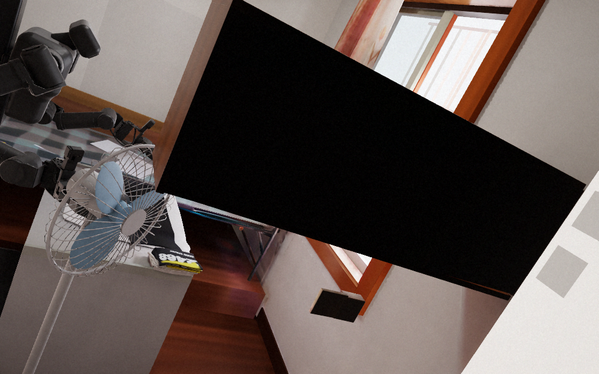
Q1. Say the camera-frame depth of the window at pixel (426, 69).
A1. about 2.4 meters

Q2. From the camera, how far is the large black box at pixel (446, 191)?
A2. about 1.2 meters

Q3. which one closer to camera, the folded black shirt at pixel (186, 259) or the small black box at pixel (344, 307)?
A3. the small black box

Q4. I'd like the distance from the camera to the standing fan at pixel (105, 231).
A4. about 1.2 meters

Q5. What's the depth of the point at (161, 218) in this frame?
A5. about 2.0 meters

